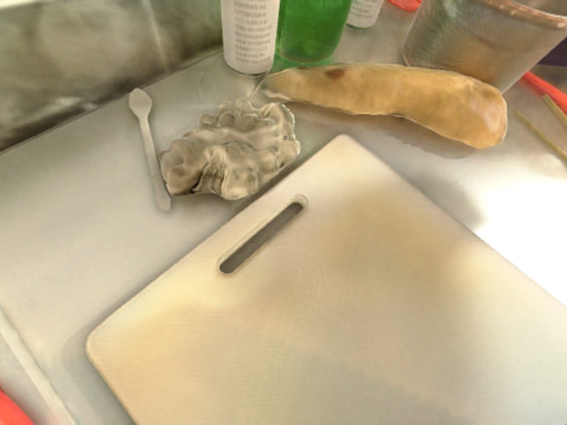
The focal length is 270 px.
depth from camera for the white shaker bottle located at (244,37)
Roughly 28.8 centimeters from the viewpoint.
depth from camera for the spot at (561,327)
Roughly 22.6 centimeters from the viewpoint.
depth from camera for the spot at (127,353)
Roughly 17.9 centimeters from the viewpoint.
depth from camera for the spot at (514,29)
Roughly 27.9 centimeters from the viewpoint.
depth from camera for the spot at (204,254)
Roughly 21.4 centimeters from the viewpoint.
